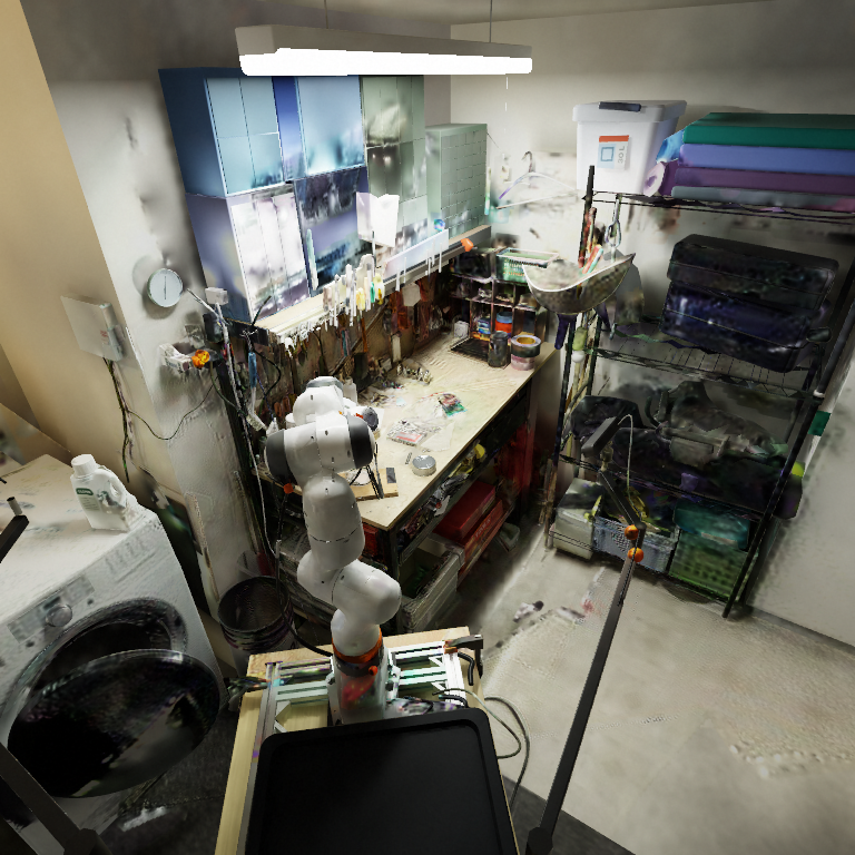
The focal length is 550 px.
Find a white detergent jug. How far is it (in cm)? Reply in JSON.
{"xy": [102, 512], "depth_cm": 159.2}
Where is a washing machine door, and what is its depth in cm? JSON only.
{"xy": [92, 736], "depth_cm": 147.5}
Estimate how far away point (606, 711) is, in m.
2.132
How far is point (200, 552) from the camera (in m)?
1.948
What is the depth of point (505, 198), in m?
2.618
